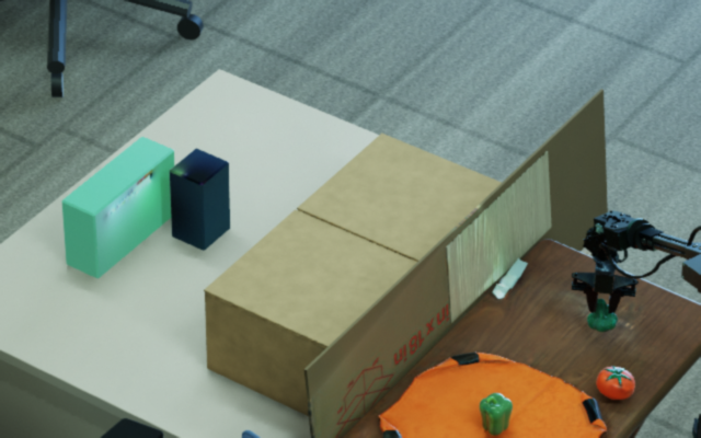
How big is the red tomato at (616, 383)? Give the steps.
Actual span ≈ 5.9 cm
Edge pixels: (597, 379), (634, 387)
Span in the image = √((634 − 597)² + (387 − 379)²) = 38 px
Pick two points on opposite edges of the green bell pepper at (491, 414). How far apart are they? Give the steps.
Actual span ≈ 4.6 cm
Edge pixels: (481, 414), (511, 414)
Span in the image = 511 − 481 = 30 px
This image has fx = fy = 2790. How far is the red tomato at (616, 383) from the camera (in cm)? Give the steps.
Depth = focal length × actual span ÷ span in the image = 2790 × 5.9 ÷ 38 = 433.2 cm
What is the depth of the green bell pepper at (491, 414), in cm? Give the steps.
Depth = focal length × actual span ÷ span in the image = 2790 × 4.6 ÷ 30 = 427.8 cm
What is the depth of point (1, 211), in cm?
585.9
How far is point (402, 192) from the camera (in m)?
4.596
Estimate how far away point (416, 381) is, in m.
4.306
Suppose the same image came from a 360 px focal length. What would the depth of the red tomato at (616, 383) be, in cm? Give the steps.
Depth = focal length × actual span ÷ span in the image = 360 × 5.9 ÷ 38 = 55.9 cm
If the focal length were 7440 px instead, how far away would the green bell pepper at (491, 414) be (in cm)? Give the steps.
Depth = focal length × actual span ÷ span in the image = 7440 × 4.6 ÷ 30 = 1140.8 cm
